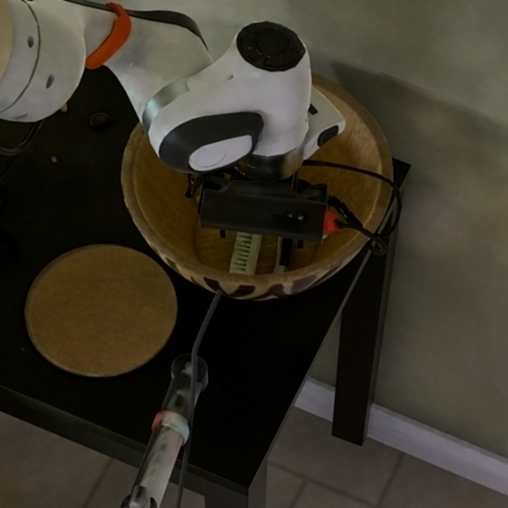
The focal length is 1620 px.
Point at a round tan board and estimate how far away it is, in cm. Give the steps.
Pixel: (124, 302)
Edges: (24, 310), (177, 310)
Size in the image = 177 − 24 = 153 px
True size ≈ 18.3 cm
Distance = focal length × true size / size in the image = 1620 × 18.3 / 153 = 193.8 cm
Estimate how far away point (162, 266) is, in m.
1.980
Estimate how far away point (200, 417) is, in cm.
187.5
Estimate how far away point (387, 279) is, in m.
2.250
